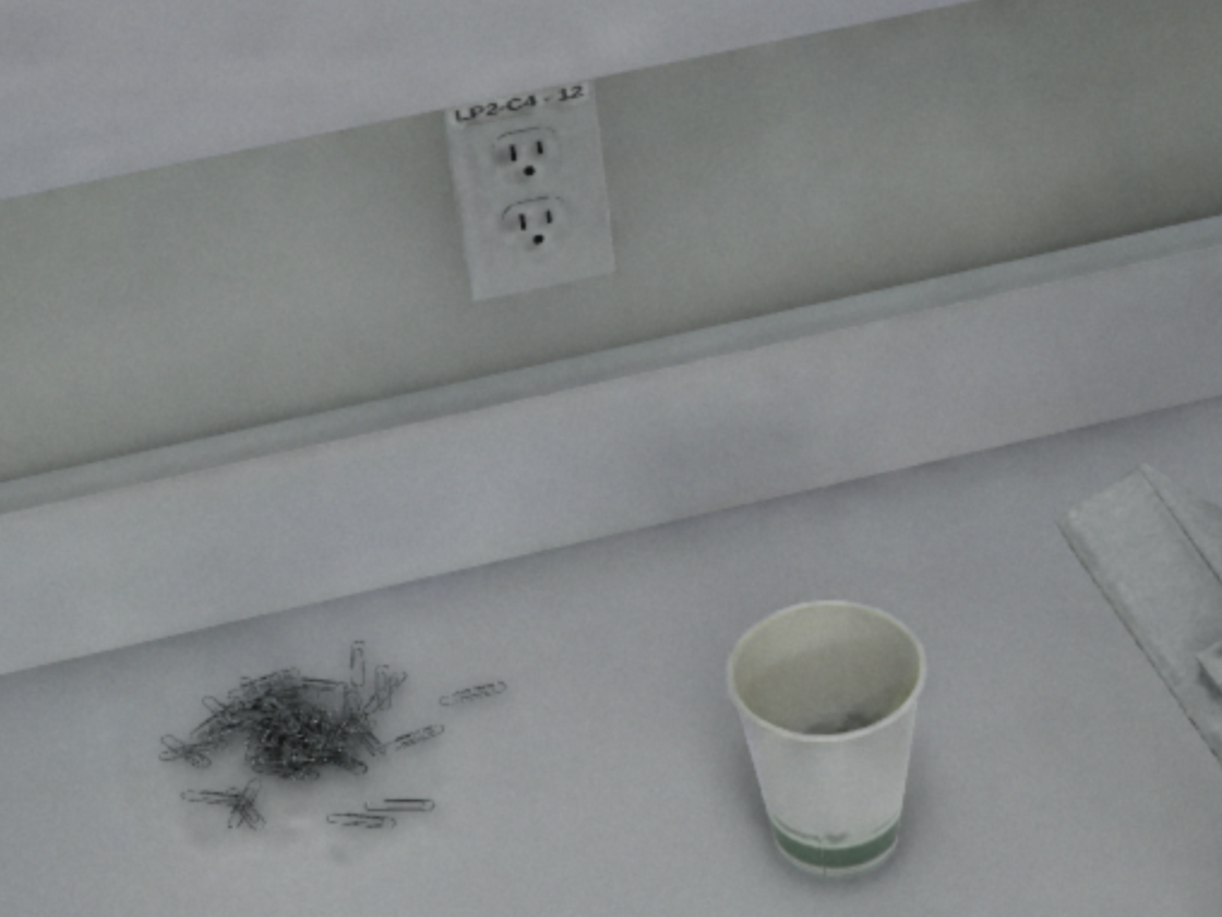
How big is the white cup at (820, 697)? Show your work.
True size ≈ 12.5 cm
Endpoints: (790, 866), (838, 600)
Size in the image = √((838 - 790)² + (866 - 600)²) = 270 px
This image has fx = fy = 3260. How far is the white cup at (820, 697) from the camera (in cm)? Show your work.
Distance = focal length · true size / size in the image = 3260 · 12.5 / 270 = 150.9 cm
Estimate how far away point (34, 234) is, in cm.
148.6
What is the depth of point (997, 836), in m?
1.512
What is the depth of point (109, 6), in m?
1.076
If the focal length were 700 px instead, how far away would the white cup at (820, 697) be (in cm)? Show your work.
Distance = focal length · true size / size in the image = 700 · 12.5 / 270 = 32.4 cm
